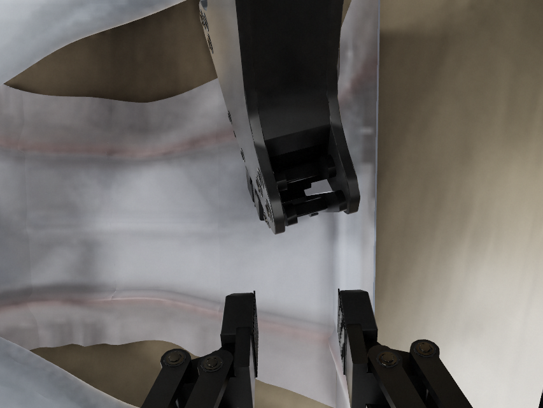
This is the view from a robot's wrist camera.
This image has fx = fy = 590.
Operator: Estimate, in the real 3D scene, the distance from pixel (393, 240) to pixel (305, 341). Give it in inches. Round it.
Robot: Around 2in.
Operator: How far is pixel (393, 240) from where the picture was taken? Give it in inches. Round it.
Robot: The depth is 10in.
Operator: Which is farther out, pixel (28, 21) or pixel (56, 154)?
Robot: Pixel (56, 154) is the more distant one.
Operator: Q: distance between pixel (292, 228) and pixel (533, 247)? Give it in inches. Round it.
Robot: About 4in, straight-line.
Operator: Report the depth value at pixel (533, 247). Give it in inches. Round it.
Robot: Maybe 10in.
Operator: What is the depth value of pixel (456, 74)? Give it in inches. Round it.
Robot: 9in, roughly.
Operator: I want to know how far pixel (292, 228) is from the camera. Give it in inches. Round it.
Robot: Somewhere near 10in.
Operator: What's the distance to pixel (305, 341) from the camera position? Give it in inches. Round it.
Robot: I'd say 10in.
